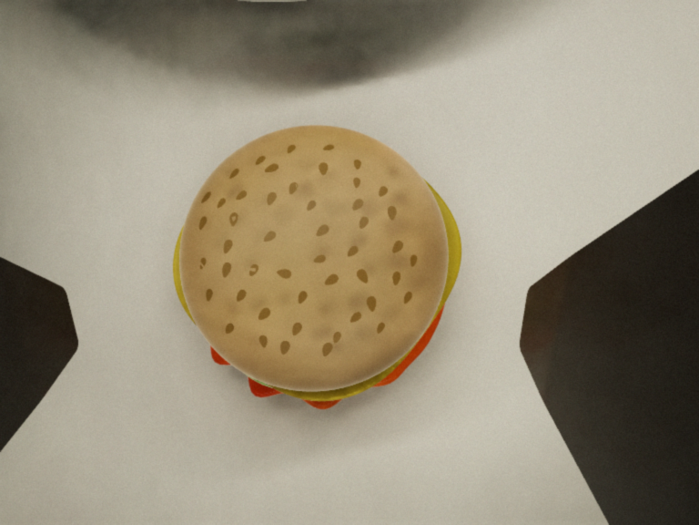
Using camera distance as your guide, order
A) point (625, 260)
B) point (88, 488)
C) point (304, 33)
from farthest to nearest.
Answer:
1. point (304, 33)
2. point (88, 488)
3. point (625, 260)

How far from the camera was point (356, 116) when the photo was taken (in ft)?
0.651

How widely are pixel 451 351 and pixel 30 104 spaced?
16.4cm

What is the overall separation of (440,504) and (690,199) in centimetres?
15.2

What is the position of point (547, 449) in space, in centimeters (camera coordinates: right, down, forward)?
(6.1, 5.8, 18.3)

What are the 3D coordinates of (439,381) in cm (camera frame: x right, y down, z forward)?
(2.8, 3.8, 18.6)

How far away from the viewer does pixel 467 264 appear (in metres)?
0.191

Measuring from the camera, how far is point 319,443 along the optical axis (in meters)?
0.184

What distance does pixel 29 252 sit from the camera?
0.634 feet

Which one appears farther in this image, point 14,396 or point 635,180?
point 635,180

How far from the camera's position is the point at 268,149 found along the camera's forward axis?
0.451 feet

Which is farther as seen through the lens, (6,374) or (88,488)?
(88,488)

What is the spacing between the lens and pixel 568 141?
7.74 inches

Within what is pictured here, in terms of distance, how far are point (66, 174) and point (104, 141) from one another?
0.65 inches

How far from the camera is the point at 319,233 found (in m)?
0.128

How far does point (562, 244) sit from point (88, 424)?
0.162 m

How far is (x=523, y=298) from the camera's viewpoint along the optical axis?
0.621 ft
